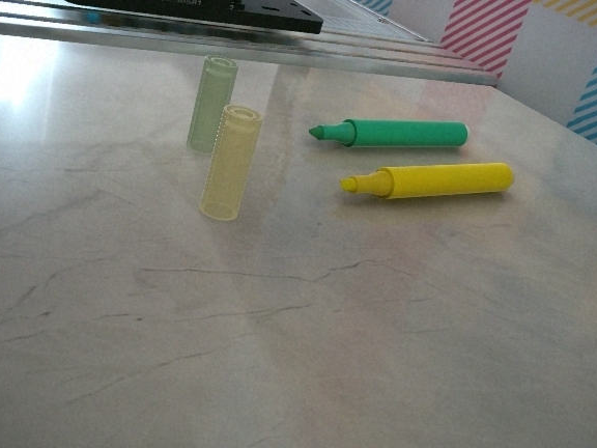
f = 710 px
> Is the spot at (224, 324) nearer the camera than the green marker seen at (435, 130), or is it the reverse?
the spot at (224, 324)
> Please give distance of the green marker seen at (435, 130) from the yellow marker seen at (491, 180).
2.2 inches
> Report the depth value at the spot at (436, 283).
10.8 inches
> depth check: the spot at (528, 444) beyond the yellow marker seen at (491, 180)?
no
